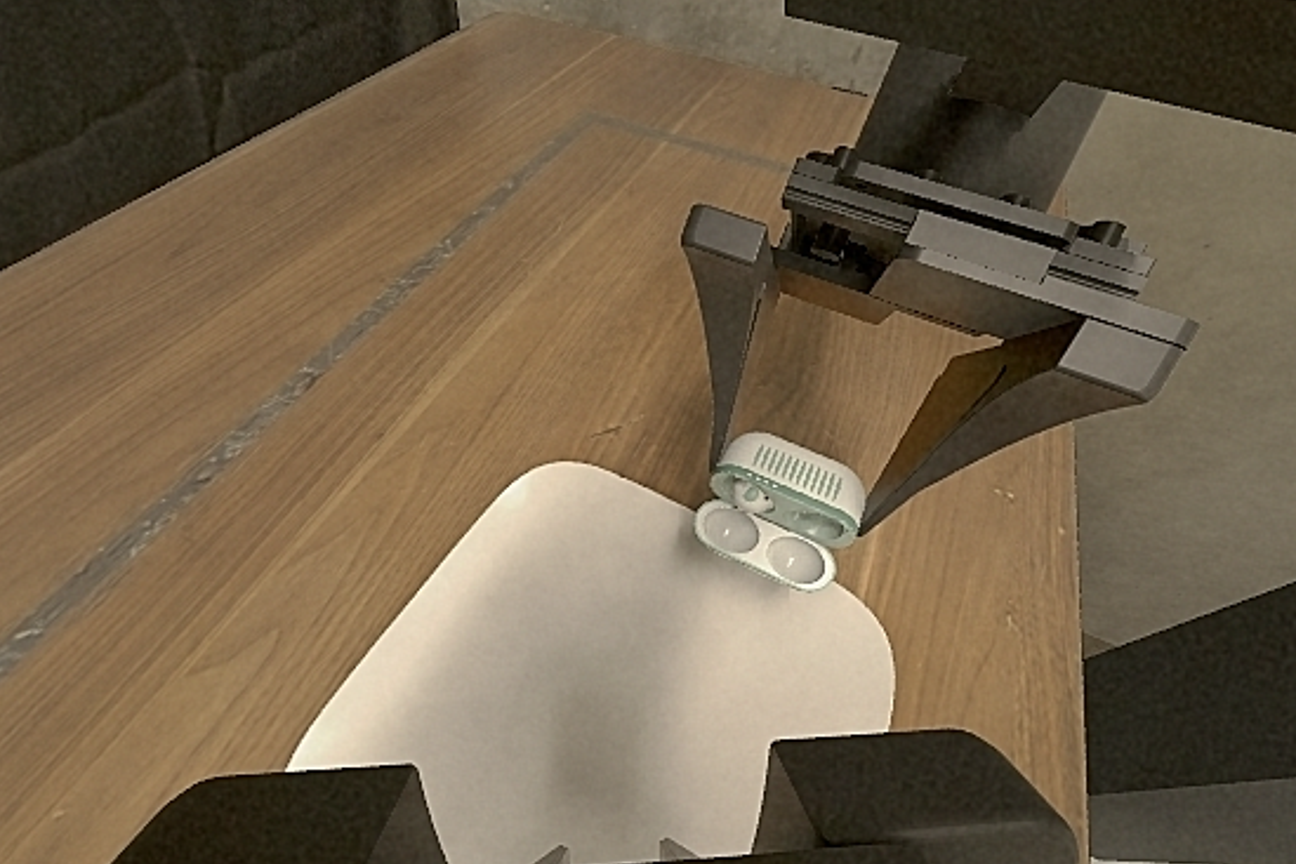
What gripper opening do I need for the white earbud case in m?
0.060 meters
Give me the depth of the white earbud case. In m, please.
0.207 meters
